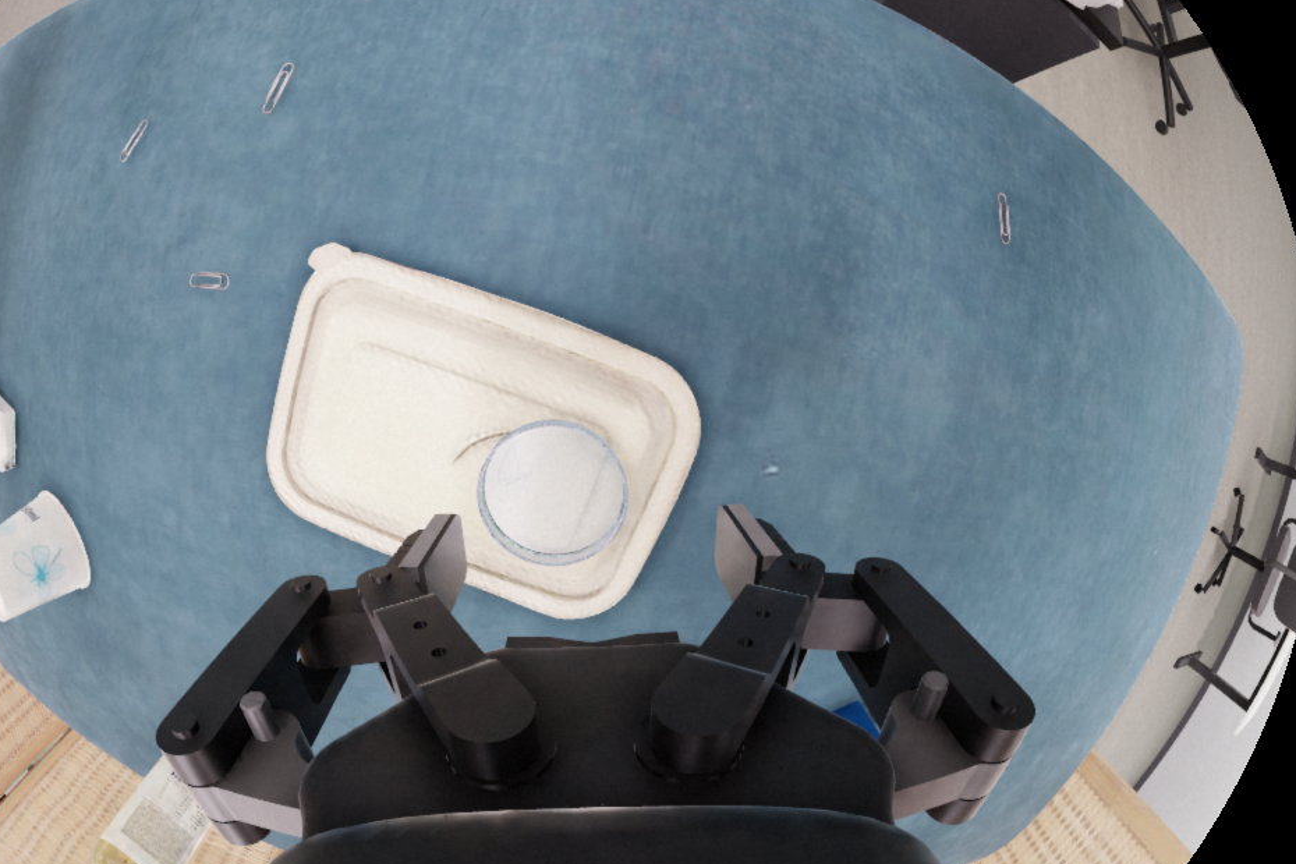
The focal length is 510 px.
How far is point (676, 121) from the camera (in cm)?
17.9
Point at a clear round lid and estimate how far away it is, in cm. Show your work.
Location: (563, 513)
Opposite edges: (476, 492), (628, 492)
Apparent size = 628 - 476 = 152 px
Physical size ≈ 6.3 cm
Distance from the camera = focal length * physical size / apparent size = 510 * 6.3 / 152 = 21.1 cm
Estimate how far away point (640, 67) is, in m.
0.172
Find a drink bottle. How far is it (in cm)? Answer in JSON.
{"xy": [167, 808], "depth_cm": 20.2}
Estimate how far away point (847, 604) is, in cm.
9.6
